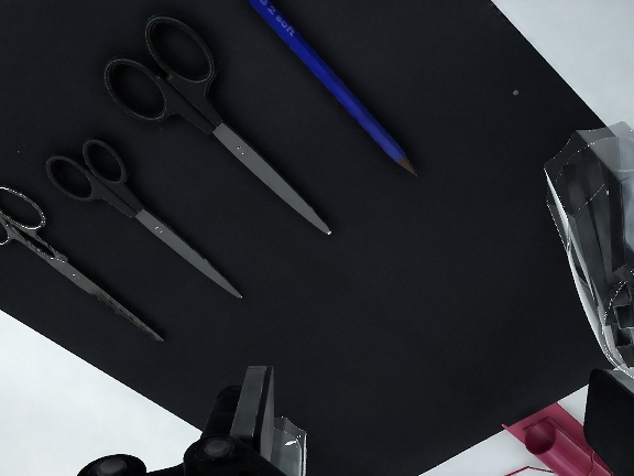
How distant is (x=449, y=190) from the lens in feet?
1.028

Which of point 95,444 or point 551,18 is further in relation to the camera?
point 95,444

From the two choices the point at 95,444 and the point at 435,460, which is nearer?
the point at 435,460

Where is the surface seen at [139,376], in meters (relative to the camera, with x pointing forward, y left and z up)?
(0.423, 0.140, -0.109)

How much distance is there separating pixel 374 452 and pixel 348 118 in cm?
28.7

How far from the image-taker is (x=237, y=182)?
0.322 meters

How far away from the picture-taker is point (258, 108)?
0.297m

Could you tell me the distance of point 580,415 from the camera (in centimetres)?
40.6

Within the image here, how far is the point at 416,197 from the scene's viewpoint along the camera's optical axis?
31.8cm

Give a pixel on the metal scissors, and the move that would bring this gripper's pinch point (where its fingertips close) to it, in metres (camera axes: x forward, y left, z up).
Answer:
(94,285), offset (0.208, 0.184, 0.009)

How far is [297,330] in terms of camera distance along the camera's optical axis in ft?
1.244

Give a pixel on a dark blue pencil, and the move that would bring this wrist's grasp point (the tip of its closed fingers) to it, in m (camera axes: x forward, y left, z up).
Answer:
(384, 140), offset (0.130, -0.006, 0.094)

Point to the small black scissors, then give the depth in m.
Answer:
[138, 209], 0.331 m

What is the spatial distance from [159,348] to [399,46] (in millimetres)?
273

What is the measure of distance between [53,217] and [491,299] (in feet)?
0.948

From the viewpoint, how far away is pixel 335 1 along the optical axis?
0.867 feet

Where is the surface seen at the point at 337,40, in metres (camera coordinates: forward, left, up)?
(0.274, -0.010, 0.100)

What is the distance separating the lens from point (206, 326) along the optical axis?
0.388 m

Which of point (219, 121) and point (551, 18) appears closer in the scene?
point (551, 18)

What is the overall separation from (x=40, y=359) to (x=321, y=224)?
26.6cm
